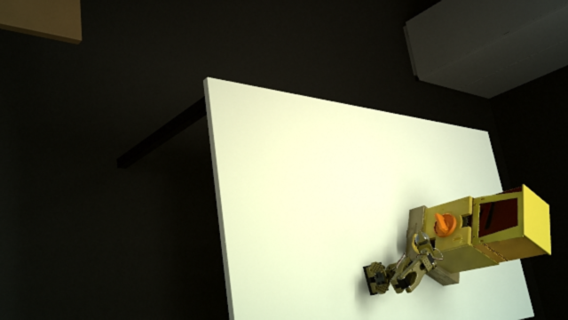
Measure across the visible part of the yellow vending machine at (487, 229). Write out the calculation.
True size ~ 24.9 cm
Endpoints: (481, 196), (494, 265)
Size in the image = sqrt((494 - 481)**2 + (265 - 196)**2) = 70 px
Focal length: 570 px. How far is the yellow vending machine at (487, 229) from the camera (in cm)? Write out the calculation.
Depth = focal length * true size / size in the image = 570 * 24.9 / 70 = 202.8 cm
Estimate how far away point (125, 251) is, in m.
2.237
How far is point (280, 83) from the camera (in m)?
3.087
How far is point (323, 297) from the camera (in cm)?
181.4
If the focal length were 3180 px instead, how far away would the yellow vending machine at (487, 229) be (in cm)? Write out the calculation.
Depth = focal length * true size / size in the image = 3180 * 24.9 / 70 = 1131.2 cm
